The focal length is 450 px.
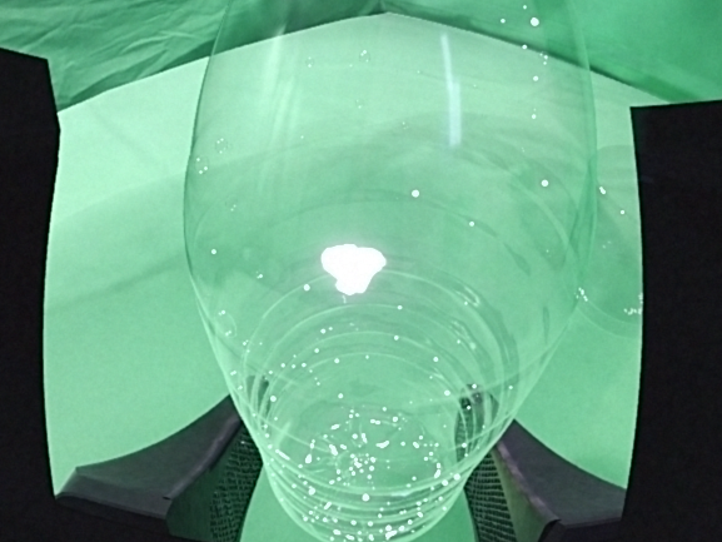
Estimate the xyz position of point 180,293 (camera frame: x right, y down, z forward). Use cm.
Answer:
(-9.9, 1.3, 23.6)

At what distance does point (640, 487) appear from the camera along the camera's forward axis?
19 mm

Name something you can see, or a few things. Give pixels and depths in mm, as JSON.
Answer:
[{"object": "clear water bottle", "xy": [423, 0], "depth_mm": 29}]

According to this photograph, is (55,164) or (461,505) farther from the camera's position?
(461,505)

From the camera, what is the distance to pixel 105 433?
174mm

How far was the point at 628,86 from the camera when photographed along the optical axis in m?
0.510

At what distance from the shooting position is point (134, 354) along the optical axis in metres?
0.206

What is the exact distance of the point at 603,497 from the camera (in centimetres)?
7.0

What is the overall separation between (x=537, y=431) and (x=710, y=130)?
195 millimetres

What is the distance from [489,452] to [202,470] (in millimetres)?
66

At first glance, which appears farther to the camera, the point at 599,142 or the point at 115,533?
the point at 599,142

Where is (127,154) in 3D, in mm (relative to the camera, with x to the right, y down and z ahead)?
(-201, -98, 343)

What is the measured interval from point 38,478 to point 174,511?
0.053 metres

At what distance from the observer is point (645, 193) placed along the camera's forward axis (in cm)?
1.9

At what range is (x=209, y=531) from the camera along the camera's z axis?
3.10 inches

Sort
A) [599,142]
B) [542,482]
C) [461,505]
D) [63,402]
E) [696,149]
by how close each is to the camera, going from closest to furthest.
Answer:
1. [696,149]
2. [542,482]
3. [461,505]
4. [63,402]
5. [599,142]

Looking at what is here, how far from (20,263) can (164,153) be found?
36.6 centimetres

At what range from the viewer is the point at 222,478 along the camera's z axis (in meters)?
0.090
